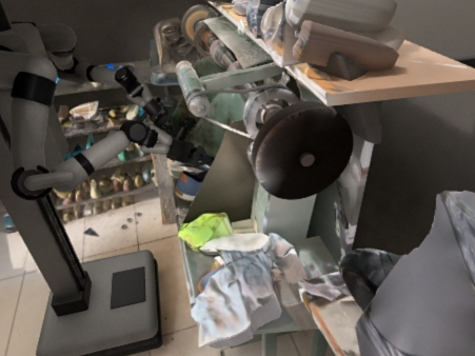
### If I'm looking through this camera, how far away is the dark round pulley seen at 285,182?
The dark round pulley seen at 285,182 has a depth from the camera of 0.666 m.

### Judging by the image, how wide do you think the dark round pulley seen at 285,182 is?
The width across the dark round pulley seen at 285,182 works out to 0.186 m.

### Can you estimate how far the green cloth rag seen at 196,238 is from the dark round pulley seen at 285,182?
In the real scene, the dark round pulley seen at 285,182 and the green cloth rag seen at 196,238 are separated by 0.462 m, point to point.

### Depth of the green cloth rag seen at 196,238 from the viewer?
From the lens, the green cloth rag seen at 196,238 is about 1.038 m away.

